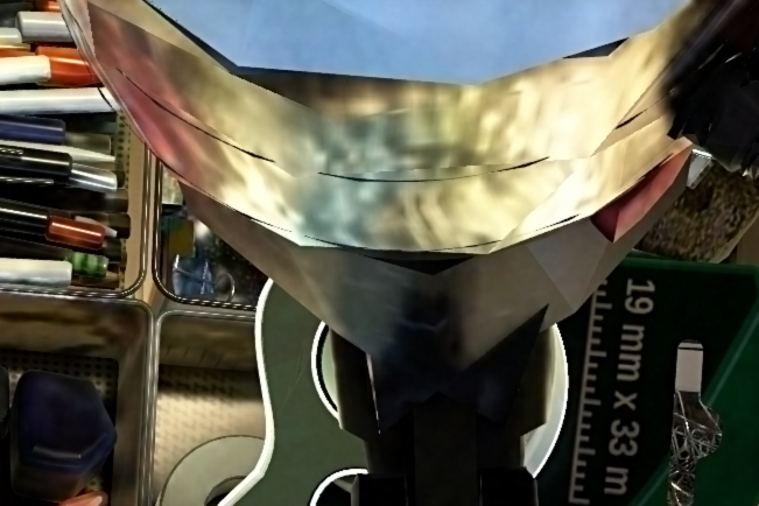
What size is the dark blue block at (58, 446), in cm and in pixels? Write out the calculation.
True size ≈ 4.3 cm
Opposite edges: (48, 501), (73, 376)
Size in pixels = √((73 − 48)² + (501 − 376)²) = 127 px
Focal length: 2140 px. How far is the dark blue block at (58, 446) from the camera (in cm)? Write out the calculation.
Depth = focal length × true size / size in pixels = 2140 × 4.3 / 127 = 72.5 cm
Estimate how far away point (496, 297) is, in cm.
28.2
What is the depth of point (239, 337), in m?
0.720
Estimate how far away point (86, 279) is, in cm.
71.3
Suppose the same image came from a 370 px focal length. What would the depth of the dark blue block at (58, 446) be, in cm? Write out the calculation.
Depth = focal length × true size / size in pixels = 370 × 4.3 / 127 = 12.5 cm
